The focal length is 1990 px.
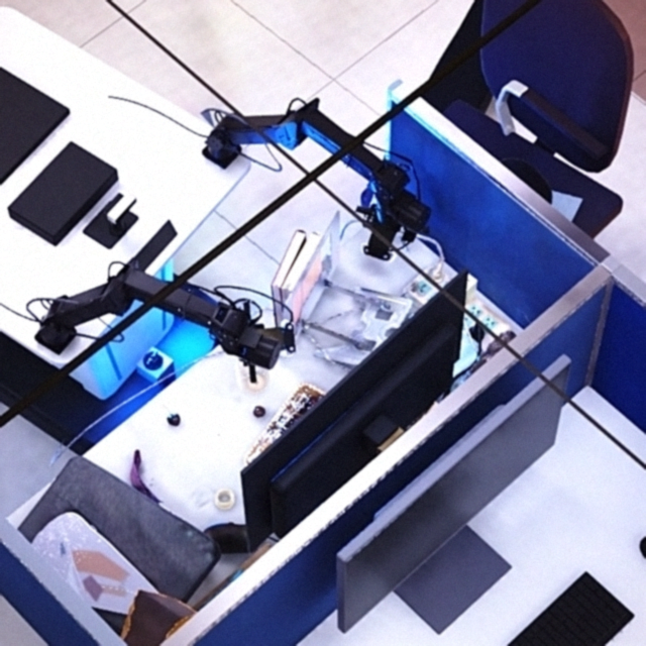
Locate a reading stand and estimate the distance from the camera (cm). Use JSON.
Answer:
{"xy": [353, 354], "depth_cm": 429.5}

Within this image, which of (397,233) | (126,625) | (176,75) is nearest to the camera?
(126,625)

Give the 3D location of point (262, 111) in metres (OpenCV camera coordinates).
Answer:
(-0.169, -0.595, 5.597)

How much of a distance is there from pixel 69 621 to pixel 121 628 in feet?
1.05

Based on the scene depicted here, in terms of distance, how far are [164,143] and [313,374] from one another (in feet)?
2.32

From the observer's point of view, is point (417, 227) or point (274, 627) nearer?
point (274, 627)

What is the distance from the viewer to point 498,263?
4.26 meters

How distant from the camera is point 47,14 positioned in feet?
18.96

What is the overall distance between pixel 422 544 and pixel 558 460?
21.26 inches

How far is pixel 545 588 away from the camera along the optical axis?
4.06m

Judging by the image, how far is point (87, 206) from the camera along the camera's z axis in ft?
14.78

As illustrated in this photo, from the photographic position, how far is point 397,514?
354.9 centimetres

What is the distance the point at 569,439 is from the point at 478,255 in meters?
0.44

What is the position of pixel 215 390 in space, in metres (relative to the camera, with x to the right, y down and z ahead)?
(-0.232, 0.145, 4.297)

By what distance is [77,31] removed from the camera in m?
5.75

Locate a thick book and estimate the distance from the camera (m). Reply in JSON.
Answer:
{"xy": [297, 273], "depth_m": 4.167}

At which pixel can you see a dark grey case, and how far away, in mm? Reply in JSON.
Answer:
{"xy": [173, 555], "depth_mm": 3987}

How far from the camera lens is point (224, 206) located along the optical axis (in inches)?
214.08

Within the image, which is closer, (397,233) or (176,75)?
(397,233)

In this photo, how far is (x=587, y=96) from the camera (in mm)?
4643
